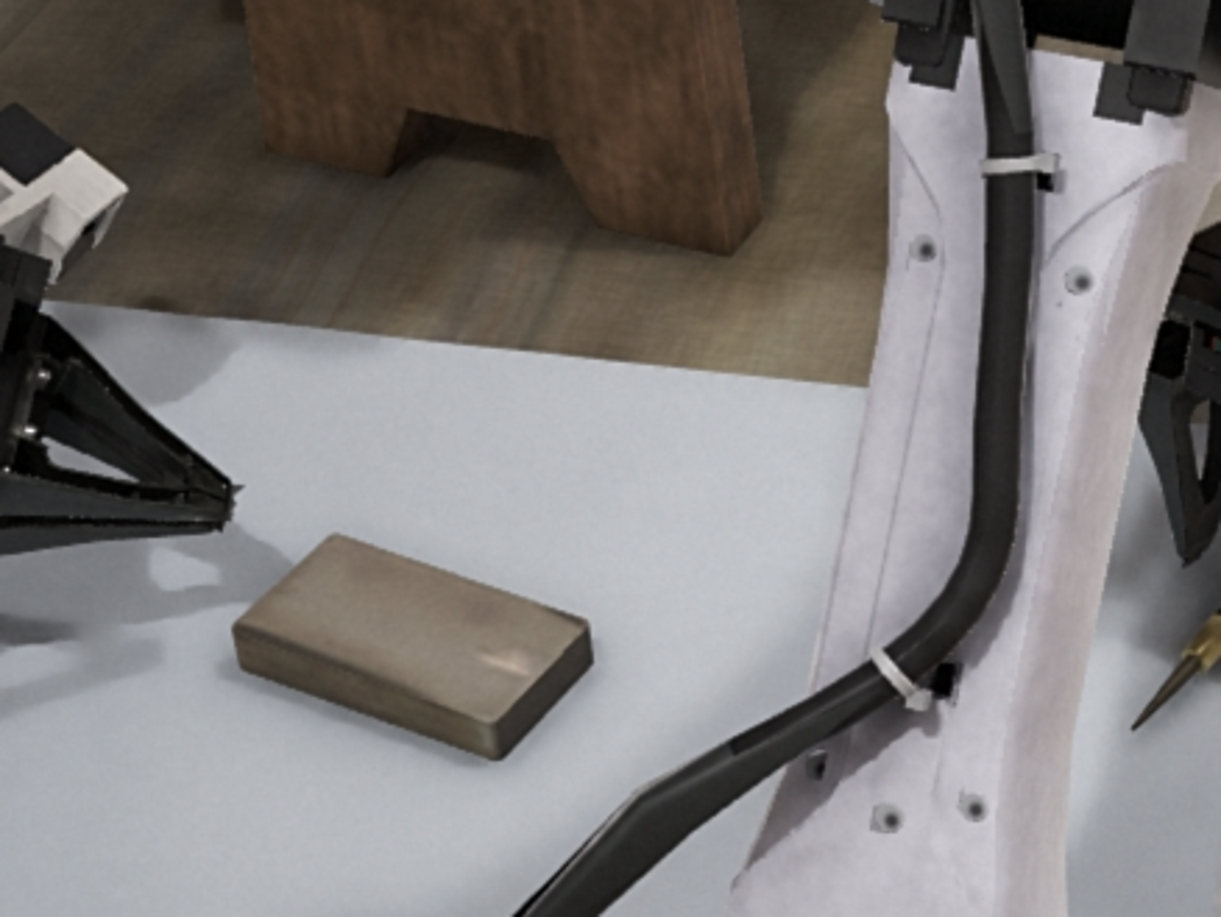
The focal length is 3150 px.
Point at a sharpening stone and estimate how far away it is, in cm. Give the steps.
Location: (425, 620)
Endpoints: (266, 593), (562, 698)
Apparent size = √((562 - 266)² + (698 - 593)²) = 314 px
Real size ≈ 10.1 cm
Distance from the camera = focal length × real size / apparent size = 3150 × 10.1 / 314 = 101.3 cm
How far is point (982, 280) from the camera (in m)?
0.622
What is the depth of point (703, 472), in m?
1.046
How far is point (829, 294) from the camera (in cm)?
112.7
